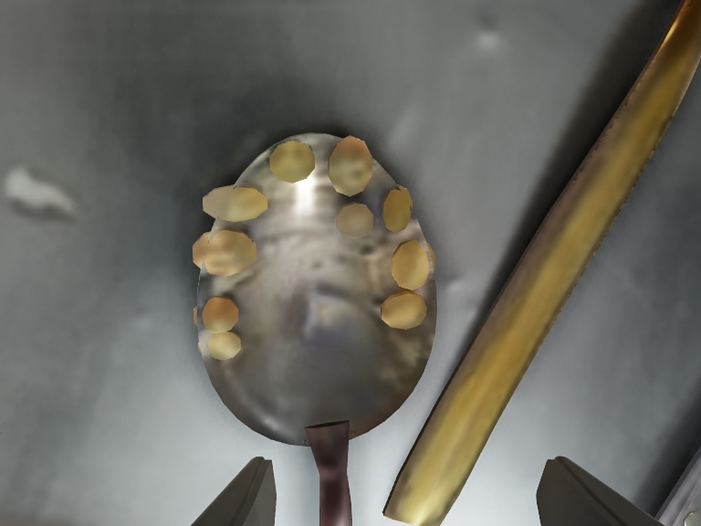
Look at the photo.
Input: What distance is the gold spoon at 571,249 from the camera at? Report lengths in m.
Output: 0.156
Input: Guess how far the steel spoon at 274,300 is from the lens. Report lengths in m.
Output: 0.149
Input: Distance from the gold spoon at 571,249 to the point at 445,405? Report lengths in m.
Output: 0.045
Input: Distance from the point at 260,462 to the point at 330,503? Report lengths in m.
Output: 0.050
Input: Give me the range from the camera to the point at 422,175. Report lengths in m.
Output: 0.149
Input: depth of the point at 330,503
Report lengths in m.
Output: 0.153
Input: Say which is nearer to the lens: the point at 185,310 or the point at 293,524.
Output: point at 185,310
